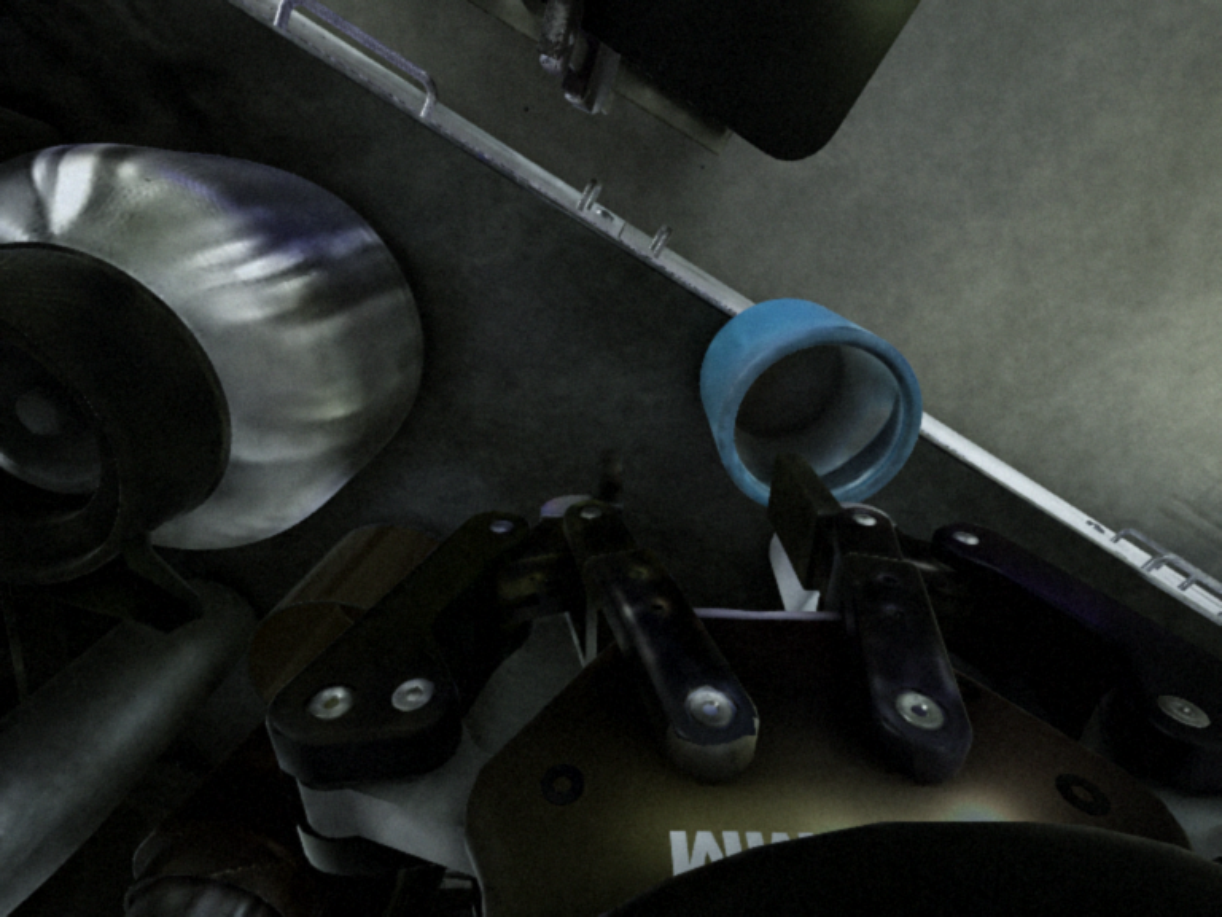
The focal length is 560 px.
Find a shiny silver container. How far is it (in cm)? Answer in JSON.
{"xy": [180, 261], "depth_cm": 18.6}
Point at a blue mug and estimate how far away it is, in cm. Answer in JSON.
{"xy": [797, 376], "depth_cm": 30.4}
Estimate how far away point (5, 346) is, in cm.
17.6
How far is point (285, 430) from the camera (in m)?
0.213
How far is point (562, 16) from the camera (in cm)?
30.7
